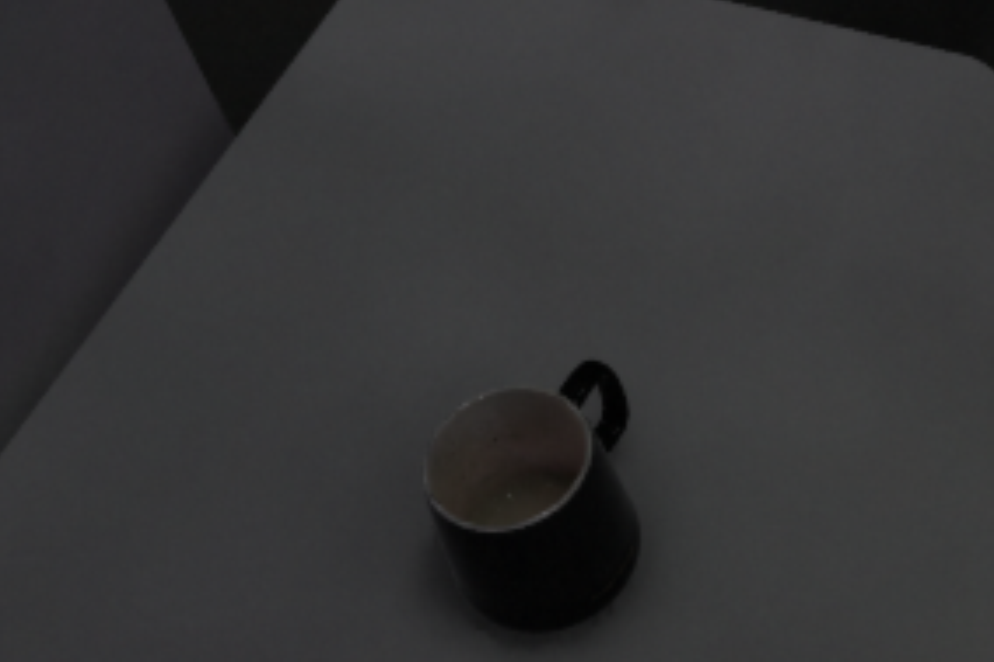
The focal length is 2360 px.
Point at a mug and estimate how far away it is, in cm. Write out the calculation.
Location: (505, 481)
Opposite edges: (506, 385), (579, 622)
Size in pixels = sqrt((579 - 506)^2 + (622 - 385)^2) = 248 px
Physical size ≈ 11.9 cm
Distance = focal length * physical size / size in pixels = 2360 * 11.9 / 248 = 113.2 cm
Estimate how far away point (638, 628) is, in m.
1.142
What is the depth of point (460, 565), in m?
1.112
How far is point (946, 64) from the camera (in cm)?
134.4
